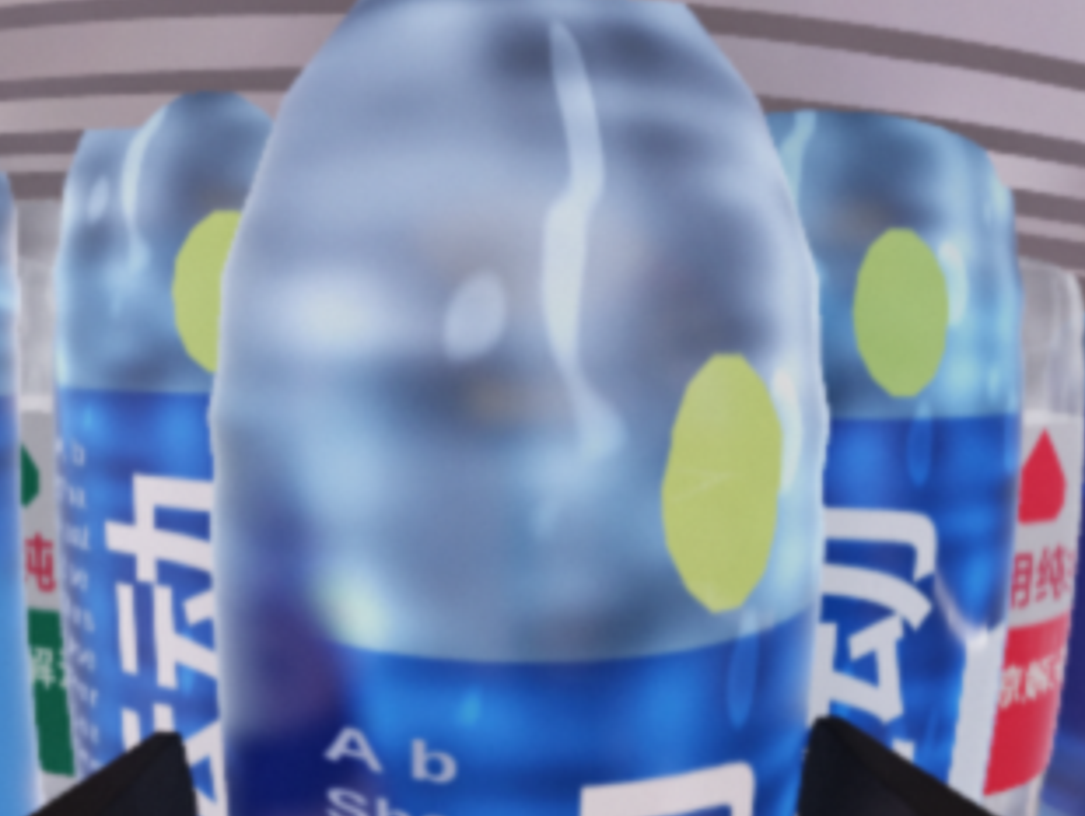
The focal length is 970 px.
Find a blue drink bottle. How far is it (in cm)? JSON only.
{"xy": [467, 656], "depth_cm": 7.6}
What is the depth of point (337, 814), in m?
0.081
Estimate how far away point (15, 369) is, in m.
0.162
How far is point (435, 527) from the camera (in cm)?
7.7
